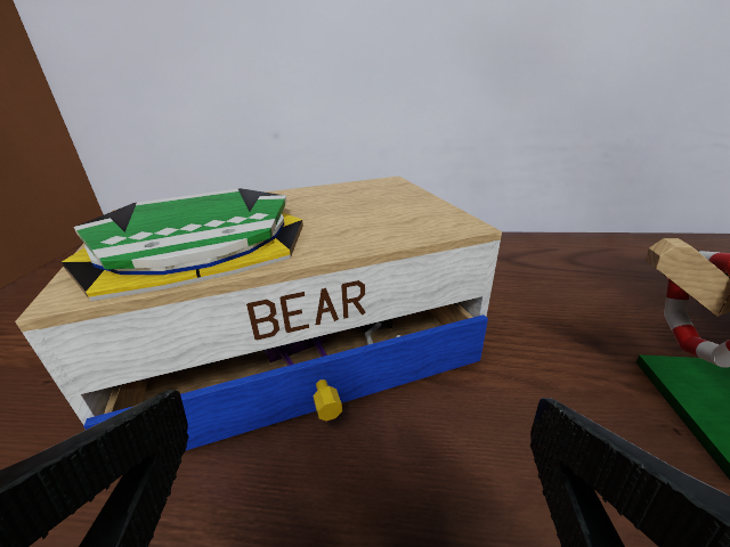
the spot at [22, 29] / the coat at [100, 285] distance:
59.5 cm
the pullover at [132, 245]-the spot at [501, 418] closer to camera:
the pullover at [132, 245]
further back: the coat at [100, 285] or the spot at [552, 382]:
the spot at [552, 382]
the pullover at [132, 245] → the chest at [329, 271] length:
12.8 cm
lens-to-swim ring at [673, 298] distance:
26.0 cm
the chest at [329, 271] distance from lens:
23.7 cm
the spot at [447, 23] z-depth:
47.3 cm
